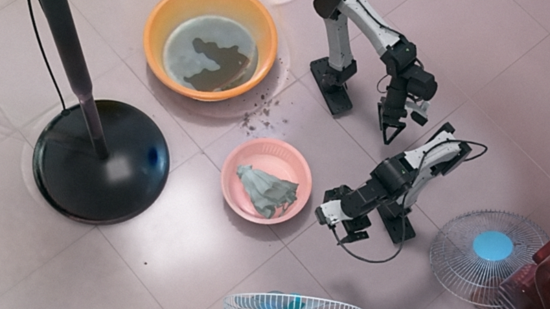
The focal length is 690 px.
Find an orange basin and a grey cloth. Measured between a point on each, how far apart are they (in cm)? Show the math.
Orange basin: at (223, 57), depth: about 221.2 cm
Grey cloth: at (265, 201), depth: about 203.6 cm
Difference in the image plane: about 48.6 cm
Depth difference = 221.2 - 203.6 = 17.6 cm
Distance = sqrt(difference in the image plane^2 + depth difference^2) = sqrt(48.6^2 + 17.6^2) = 51.7 cm
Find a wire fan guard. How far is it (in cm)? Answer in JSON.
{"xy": [497, 243], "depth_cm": 195.9}
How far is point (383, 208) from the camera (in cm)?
206.2
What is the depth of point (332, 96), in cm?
219.5
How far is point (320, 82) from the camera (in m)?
2.201
